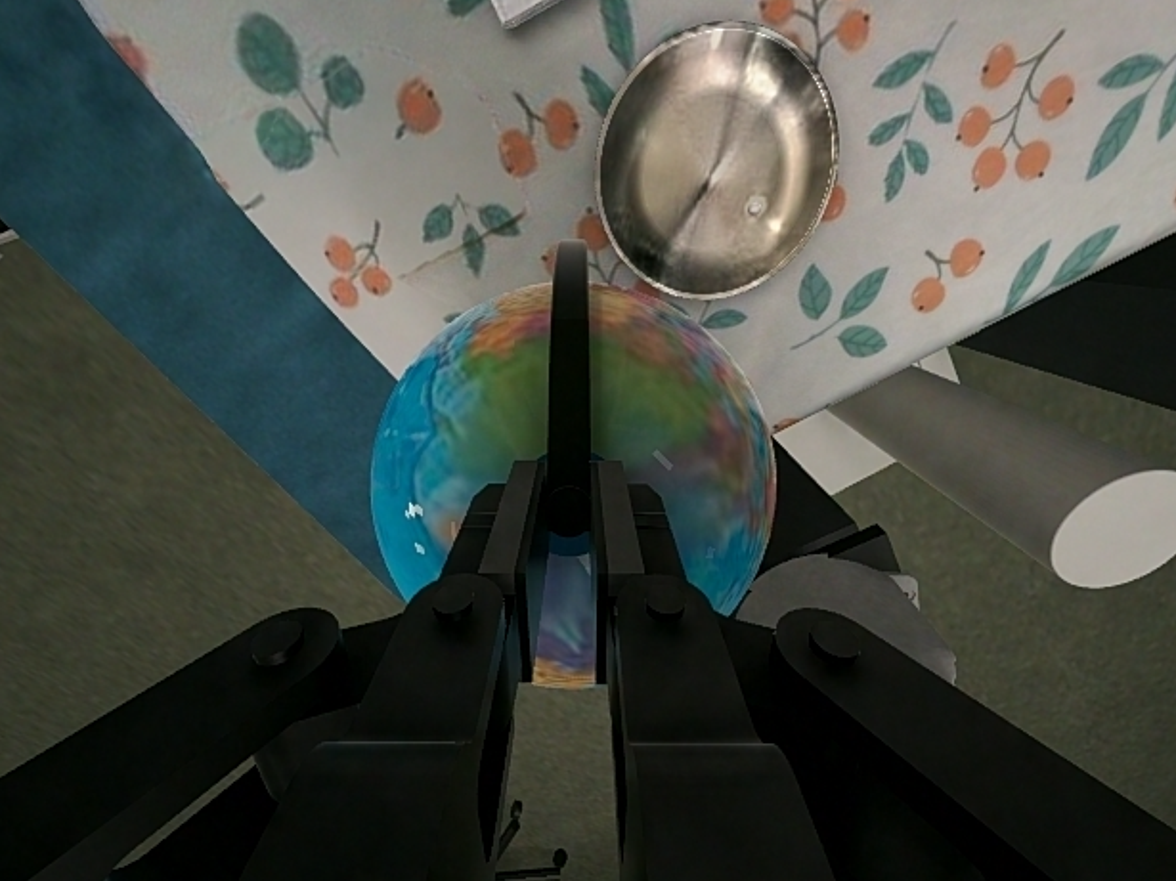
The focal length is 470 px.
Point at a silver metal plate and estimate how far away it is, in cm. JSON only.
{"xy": [737, 136], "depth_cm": 27.9}
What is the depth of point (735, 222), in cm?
29.7
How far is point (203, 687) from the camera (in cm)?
4.8
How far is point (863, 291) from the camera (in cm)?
31.9
